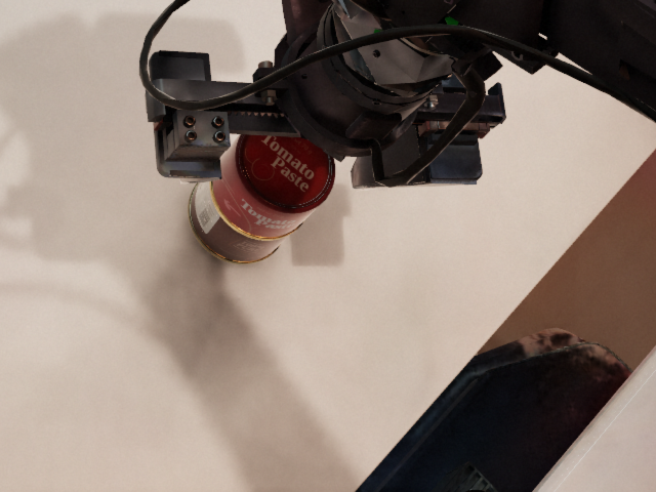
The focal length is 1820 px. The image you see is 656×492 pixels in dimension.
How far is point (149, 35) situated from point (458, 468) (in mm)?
886

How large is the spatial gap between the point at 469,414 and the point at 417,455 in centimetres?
6.9

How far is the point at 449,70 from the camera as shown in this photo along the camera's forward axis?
2.468 feet

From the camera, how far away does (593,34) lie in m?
0.651

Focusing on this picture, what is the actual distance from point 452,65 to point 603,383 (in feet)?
3.420

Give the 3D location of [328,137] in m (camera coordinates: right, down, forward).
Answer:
(0.000, -0.047, 0.788)

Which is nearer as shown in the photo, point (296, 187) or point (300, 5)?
point (300, 5)

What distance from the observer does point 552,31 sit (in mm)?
664

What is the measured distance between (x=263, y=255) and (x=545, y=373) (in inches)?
32.13

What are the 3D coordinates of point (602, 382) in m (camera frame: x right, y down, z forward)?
(0.261, 0.130, 1.731)

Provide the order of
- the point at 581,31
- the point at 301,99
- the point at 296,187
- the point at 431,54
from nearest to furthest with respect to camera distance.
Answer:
the point at 581,31 → the point at 431,54 → the point at 301,99 → the point at 296,187

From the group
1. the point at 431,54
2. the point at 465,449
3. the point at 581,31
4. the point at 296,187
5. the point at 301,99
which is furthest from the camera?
the point at 465,449

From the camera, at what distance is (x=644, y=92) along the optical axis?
0.644 metres

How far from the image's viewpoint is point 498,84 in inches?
33.55

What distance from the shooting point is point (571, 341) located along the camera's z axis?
1.764 metres

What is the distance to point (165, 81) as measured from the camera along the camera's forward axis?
2.588 ft

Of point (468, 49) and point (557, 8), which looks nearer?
point (557, 8)

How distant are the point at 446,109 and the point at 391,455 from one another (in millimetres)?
851

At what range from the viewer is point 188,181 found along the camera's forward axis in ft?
2.875

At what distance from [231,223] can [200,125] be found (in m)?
0.114

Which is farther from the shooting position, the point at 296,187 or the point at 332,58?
the point at 296,187

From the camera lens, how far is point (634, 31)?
24.87 inches

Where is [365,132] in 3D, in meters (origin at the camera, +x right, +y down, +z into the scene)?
(0.016, -0.049, 0.782)
